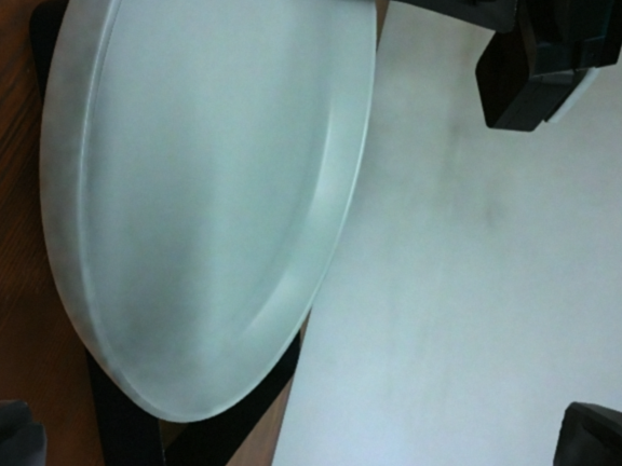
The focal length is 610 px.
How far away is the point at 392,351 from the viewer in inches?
22.52

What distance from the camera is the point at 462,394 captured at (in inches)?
20.95

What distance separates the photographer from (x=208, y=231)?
0.21 m

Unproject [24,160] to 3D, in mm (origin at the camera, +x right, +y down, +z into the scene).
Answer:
(-122, -31, 261)

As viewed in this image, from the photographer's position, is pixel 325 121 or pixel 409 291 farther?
pixel 409 291

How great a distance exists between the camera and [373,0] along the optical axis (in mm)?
250

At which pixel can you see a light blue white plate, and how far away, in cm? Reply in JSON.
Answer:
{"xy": [228, 180], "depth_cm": 21.5}

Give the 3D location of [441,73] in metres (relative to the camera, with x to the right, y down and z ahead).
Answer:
(0.164, -0.201, 0.764)

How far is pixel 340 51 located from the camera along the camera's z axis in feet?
0.88

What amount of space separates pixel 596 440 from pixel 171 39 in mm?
146

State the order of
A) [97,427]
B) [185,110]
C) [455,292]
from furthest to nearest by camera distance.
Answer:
[455,292] > [97,427] > [185,110]

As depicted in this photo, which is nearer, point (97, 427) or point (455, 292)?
point (97, 427)

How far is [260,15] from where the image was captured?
0.683 feet

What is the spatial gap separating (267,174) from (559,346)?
1.300 feet

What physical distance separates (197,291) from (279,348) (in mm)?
53

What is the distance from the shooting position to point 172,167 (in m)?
0.18

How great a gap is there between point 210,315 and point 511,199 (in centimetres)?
48.1

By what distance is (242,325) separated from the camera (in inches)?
9.85
